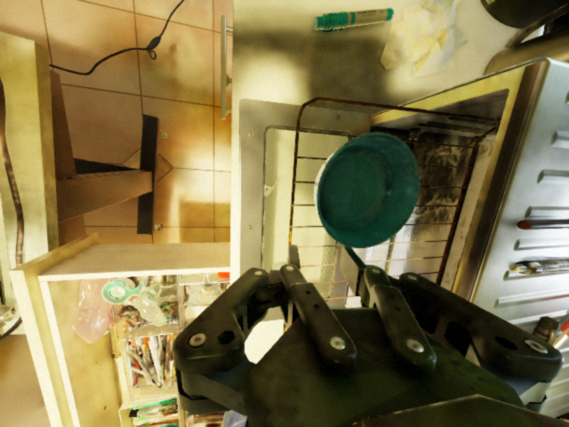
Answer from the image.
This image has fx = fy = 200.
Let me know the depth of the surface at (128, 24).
roughly 949 millimeters
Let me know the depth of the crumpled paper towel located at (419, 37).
roughly 353 millimeters
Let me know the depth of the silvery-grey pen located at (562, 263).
roughly 174 millimeters
